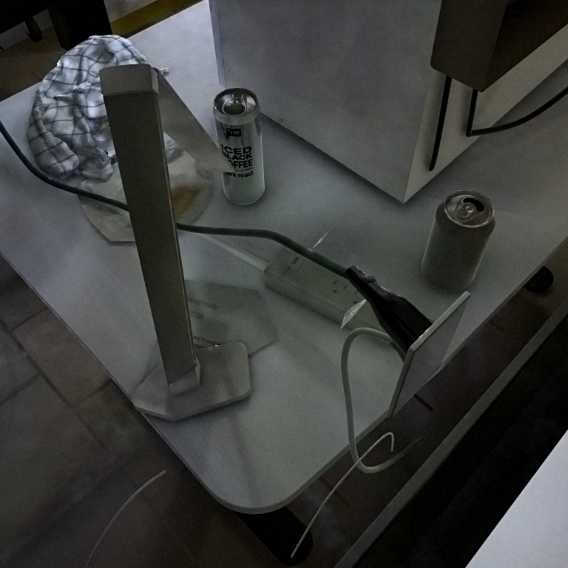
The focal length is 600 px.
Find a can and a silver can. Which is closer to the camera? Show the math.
Can: at (447, 268), depth ~ 70.6 cm
Silver can: at (242, 183), depth ~ 79.9 cm
Comparison: 70.6 < 79.9
Closer: can
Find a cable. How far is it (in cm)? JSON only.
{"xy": [328, 265], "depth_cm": 50.5}
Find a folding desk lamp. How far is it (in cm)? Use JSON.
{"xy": [180, 376], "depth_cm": 64.0}
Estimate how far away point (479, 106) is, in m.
0.813
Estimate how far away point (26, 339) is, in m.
1.590
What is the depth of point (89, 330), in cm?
72.4
